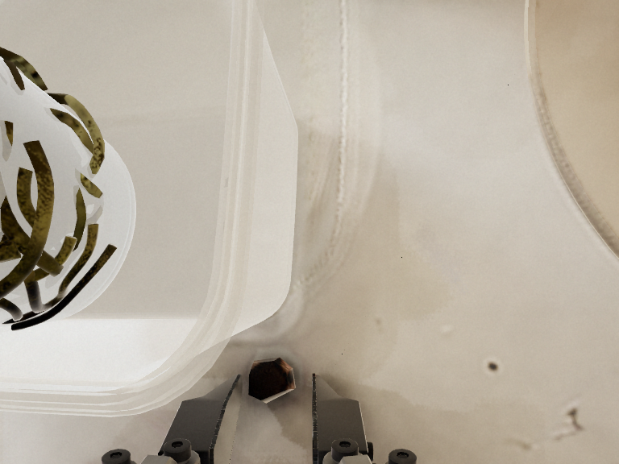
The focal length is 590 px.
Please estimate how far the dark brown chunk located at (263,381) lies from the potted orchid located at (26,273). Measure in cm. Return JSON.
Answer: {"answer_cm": 8.2}
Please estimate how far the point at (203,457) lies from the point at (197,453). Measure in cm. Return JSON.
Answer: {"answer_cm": 0.4}
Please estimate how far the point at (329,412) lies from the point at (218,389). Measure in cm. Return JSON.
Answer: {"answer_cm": 3.8}
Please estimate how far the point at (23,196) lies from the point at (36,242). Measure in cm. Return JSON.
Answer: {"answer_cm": 1.4}
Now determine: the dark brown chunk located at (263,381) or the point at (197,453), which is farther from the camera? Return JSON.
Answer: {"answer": "dark brown chunk located at (263,381)"}
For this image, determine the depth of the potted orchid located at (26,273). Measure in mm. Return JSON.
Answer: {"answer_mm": 170}
